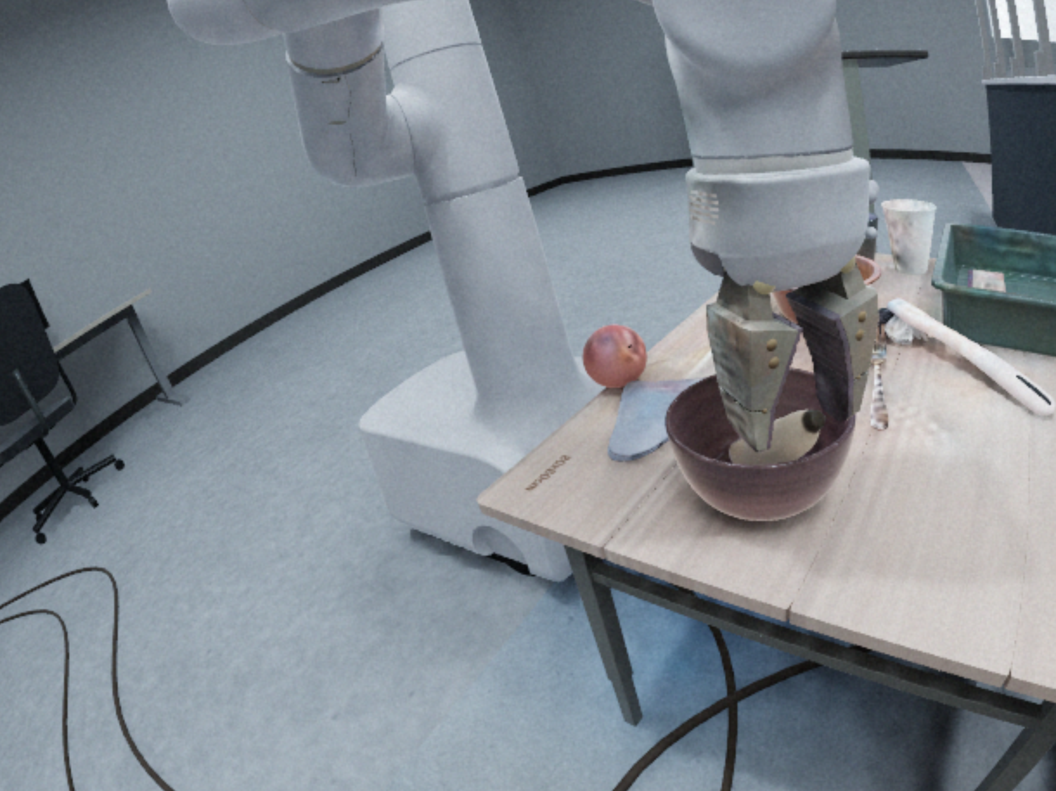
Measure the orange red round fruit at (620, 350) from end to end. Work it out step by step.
Actual size ≈ 7.0 cm
Edges: (592, 379), (637, 334)
Size in the image = √((637 - 592)² + (379 - 334)²) = 64 px
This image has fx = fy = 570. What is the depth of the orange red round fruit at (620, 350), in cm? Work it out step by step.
Distance from the camera = focal length · actual size / size in the image = 570 · 7.0 / 64 = 62.3 cm
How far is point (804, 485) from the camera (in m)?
0.346
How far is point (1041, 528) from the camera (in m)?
0.311
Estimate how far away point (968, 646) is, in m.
0.267
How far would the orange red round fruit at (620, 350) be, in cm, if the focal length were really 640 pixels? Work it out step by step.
Distance from the camera = focal length · actual size / size in the image = 640 · 7.0 / 64 = 70.0 cm
